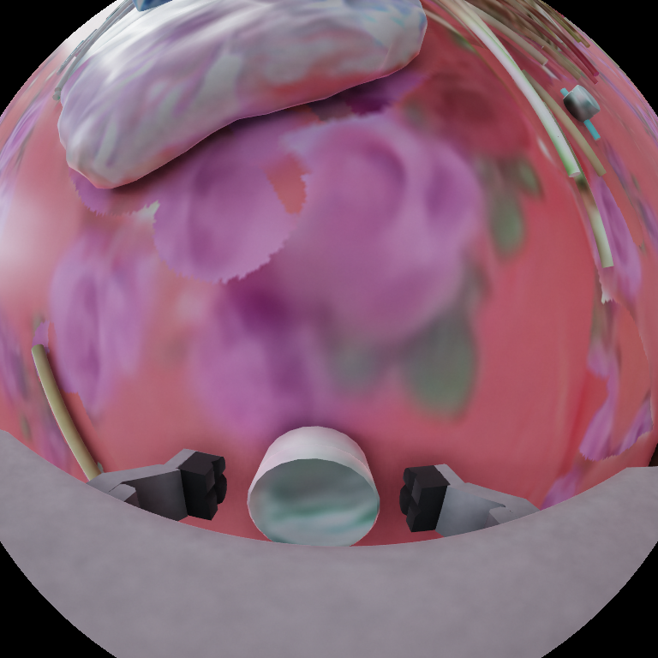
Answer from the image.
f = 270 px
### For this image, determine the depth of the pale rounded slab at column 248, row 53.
6.3 centimetres, roughly.

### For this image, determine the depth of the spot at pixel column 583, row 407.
9.7 centimetres, roughly.

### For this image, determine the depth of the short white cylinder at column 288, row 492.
6.7 centimetres, roughly.

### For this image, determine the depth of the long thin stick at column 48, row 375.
8.6 centimetres, roughly.

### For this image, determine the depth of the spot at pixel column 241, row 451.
9.3 centimetres, roughly.

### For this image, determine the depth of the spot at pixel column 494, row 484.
9.5 centimetres, roughly.

